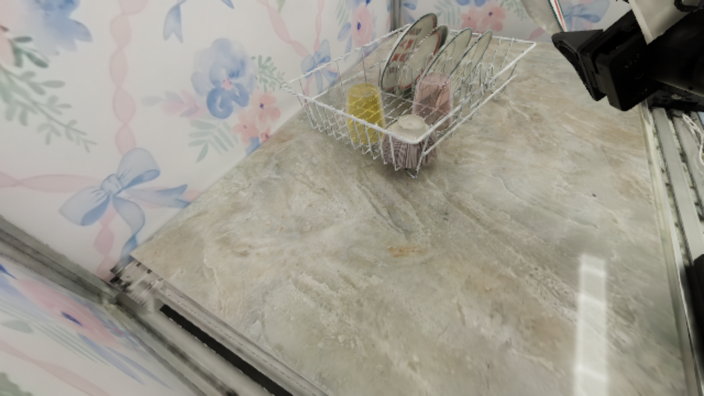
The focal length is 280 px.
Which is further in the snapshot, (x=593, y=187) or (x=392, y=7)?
(x=392, y=7)

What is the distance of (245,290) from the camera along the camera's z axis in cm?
39.9

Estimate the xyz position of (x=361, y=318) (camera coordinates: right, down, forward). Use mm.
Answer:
(12, 152, 358)

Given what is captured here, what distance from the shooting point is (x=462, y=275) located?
1.259ft

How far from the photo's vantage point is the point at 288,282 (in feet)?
1.320

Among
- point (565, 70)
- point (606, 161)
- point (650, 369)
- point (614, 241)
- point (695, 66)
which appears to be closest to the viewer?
point (695, 66)

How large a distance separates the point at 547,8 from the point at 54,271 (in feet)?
2.276

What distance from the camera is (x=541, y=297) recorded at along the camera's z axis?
13.91 inches

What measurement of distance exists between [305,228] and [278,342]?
175 mm

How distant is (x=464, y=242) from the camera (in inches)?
16.47

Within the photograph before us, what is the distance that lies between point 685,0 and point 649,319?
1.066 ft

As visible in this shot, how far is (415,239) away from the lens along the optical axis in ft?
1.414

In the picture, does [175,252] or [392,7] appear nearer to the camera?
[175,252]

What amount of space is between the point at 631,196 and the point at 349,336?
48.6cm

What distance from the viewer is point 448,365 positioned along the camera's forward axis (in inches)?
12.34

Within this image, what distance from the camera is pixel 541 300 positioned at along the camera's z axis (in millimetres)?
351

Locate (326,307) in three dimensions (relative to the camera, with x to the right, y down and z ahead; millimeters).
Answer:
(-34, 144, 372)

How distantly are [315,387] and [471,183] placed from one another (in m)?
0.392

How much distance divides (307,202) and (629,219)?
1.630 ft

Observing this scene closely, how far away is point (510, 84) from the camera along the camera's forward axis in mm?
726

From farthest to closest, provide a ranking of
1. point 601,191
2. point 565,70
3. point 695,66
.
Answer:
point 565,70
point 601,191
point 695,66

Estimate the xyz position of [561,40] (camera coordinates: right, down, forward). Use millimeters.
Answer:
(203, -153, 275)

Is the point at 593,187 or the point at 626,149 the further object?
the point at 626,149
